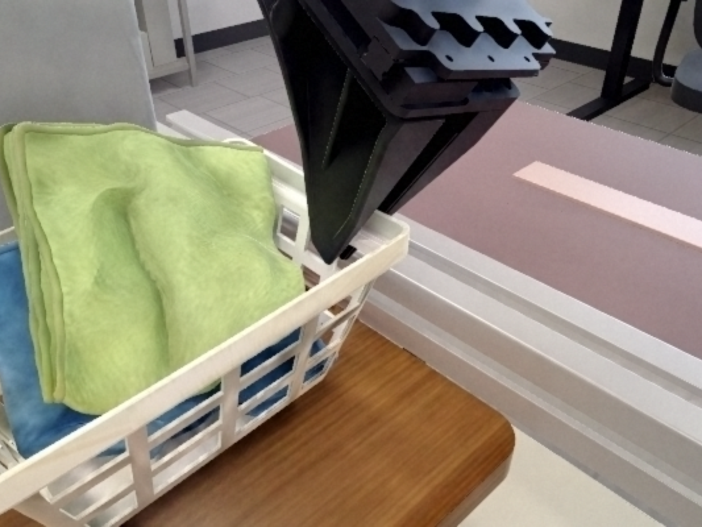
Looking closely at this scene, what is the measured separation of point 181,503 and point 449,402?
0.110 m

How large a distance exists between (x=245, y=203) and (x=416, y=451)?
0.376 feet

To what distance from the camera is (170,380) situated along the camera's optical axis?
16.0 cm

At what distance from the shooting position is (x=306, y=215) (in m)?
0.243

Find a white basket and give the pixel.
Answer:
(106, 484)

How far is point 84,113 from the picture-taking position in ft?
0.858

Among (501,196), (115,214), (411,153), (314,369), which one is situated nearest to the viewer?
(411,153)

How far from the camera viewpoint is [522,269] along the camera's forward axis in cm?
56.1

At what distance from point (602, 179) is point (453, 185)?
164 millimetres

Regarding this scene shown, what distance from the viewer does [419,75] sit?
0.163 meters

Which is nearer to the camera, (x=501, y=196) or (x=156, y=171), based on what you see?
(x=156, y=171)

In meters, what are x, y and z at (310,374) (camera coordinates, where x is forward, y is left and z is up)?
(0.247, 0.016, -0.043)

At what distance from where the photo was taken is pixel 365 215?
21.5 cm

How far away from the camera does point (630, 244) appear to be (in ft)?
1.945

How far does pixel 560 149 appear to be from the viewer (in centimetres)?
76.1

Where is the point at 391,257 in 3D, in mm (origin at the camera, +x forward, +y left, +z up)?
(209, -13, 2)

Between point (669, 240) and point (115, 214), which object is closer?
point (115, 214)

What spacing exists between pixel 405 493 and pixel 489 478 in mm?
33
